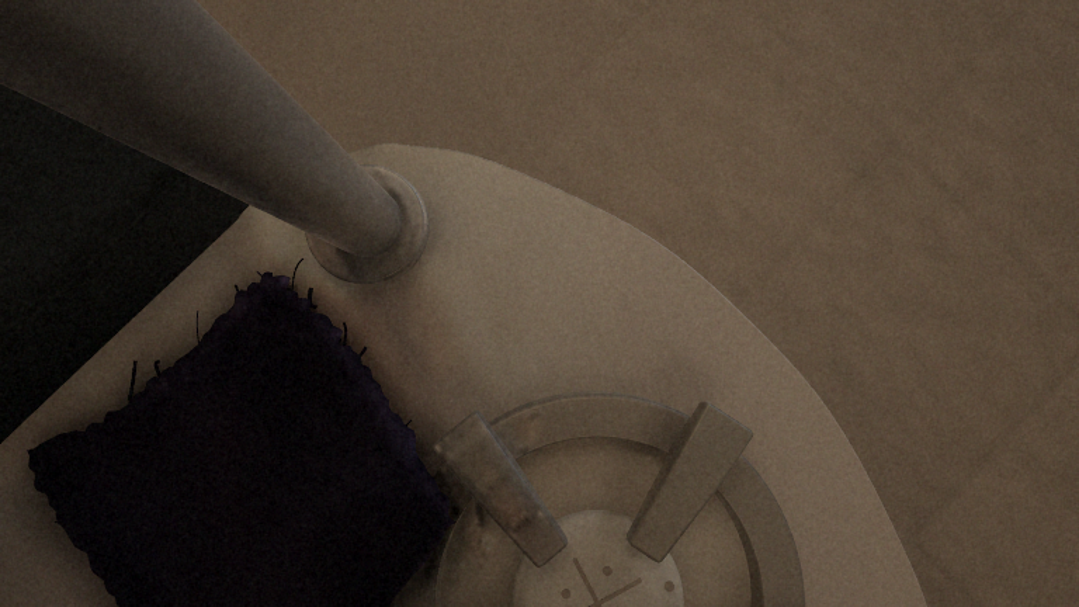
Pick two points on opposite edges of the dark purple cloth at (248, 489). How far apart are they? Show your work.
True size ≈ 10.6 cm
Edge pixels: (107, 591), (383, 394)
Size in the image = √((383 - 107)² + (591 - 394)²) = 339 px
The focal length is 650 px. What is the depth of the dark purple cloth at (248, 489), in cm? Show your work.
Depth = focal length × true size / size in the image = 650 × 10.6 / 339 = 20.3 cm
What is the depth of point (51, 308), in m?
0.286
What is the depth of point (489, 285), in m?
0.222
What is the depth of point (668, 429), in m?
0.208
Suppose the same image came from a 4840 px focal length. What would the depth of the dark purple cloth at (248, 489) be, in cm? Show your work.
Depth = focal length × true size / size in the image = 4840 × 10.6 / 339 = 151.3 cm
